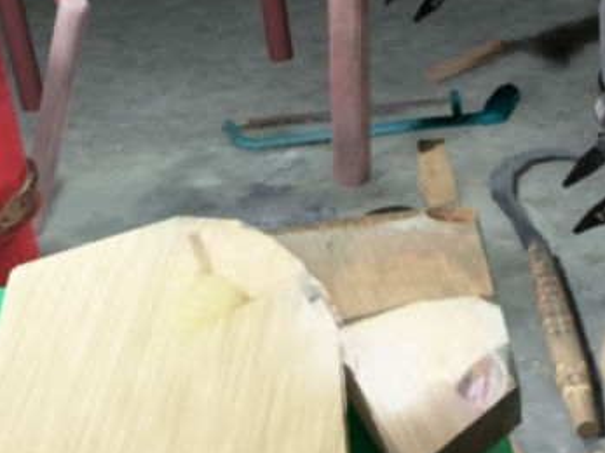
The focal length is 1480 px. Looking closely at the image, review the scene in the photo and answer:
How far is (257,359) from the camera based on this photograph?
93.9 centimetres

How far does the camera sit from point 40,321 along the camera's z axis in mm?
1030

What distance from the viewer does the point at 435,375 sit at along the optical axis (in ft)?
3.009

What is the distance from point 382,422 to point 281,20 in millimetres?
1831

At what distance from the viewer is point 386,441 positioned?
887 millimetres

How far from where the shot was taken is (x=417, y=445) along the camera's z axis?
861 millimetres

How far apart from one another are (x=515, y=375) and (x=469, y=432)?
0.055 meters

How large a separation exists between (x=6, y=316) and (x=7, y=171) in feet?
2.501

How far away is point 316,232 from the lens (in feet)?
3.563

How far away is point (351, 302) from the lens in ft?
3.282

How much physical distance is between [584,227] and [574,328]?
218 mm

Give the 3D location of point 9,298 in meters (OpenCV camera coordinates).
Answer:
(-0.207, 0.051, 1.064)

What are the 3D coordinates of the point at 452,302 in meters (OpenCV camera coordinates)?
(0.100, 0.051, 0.984)

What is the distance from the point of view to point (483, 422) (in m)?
0.881
